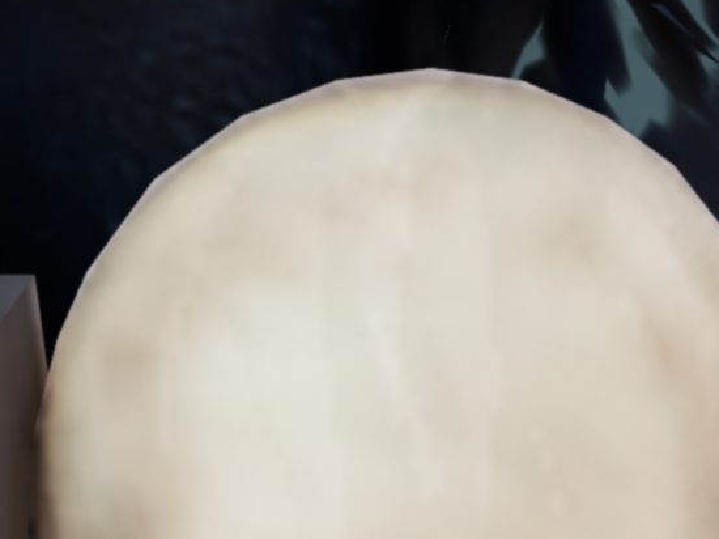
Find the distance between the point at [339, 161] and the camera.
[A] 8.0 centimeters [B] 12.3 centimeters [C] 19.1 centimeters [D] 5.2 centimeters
[A] 8.0 centimeters
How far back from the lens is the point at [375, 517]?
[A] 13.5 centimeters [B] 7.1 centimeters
[B] 7.1 centimeters
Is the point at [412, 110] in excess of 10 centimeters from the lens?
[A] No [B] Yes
[A] No
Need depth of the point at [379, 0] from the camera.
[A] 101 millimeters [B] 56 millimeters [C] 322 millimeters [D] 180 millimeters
[D] 180 millimeters
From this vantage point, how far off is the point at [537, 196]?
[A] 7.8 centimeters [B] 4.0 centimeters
[A] 7.8 centimeters
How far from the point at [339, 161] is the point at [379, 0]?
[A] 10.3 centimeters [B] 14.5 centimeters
[A] 10.3 centimeters
